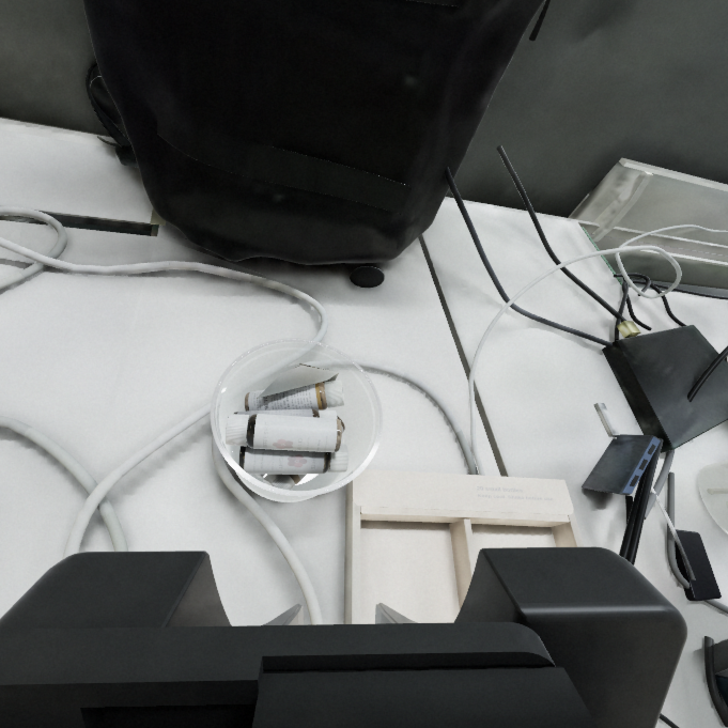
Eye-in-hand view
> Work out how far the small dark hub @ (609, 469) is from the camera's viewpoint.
369mm
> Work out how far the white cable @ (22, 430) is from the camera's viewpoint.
224mm
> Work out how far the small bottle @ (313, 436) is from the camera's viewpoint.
236mm
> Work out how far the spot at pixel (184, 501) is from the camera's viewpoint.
249mm
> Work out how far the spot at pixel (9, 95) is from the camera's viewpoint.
386mm
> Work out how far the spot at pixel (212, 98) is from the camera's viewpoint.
278mm
